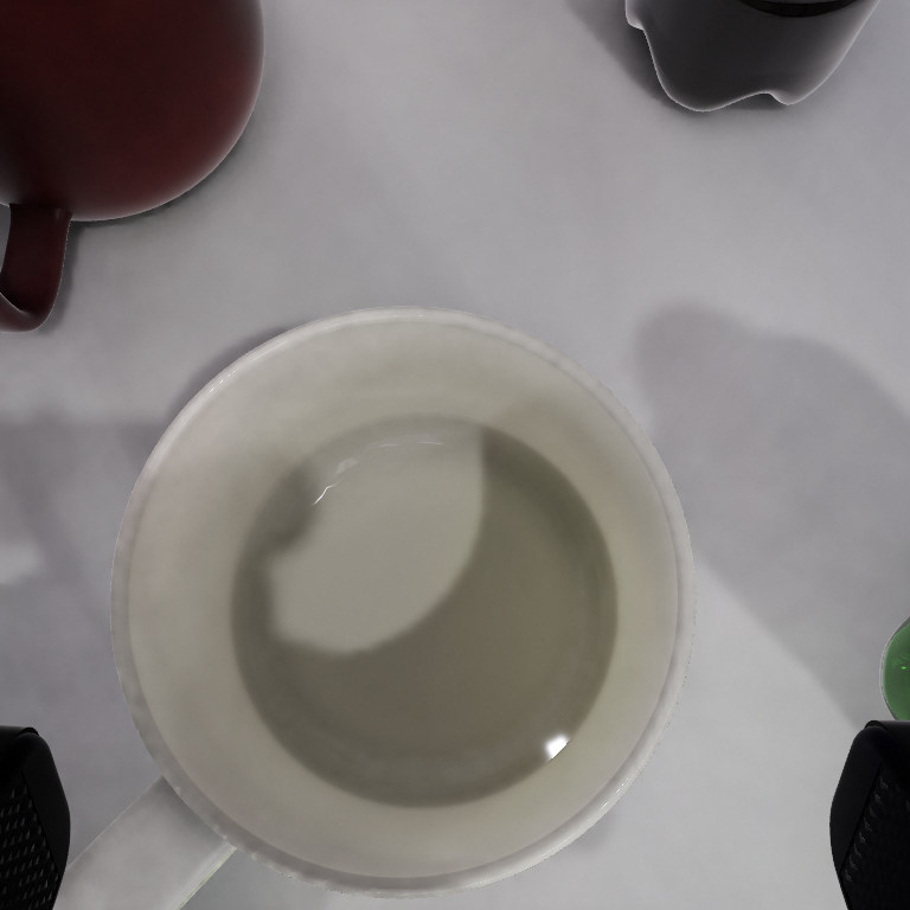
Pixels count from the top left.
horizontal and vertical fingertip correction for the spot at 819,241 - 0.094 m right and 0.023 m up.
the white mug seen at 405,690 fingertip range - 0.078 m.
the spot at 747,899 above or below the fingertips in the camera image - Below.
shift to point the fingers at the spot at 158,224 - 0.078 m left and 0.027 m up.
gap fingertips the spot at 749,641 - 0.118 m.
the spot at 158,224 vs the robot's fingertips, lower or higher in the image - Higher.
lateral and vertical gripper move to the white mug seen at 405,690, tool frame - 0.011 m left and 0.048 m down.
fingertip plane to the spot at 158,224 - 0.153 m.
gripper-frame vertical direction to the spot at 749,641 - Down.
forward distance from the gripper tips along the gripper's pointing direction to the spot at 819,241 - 0.149 m.
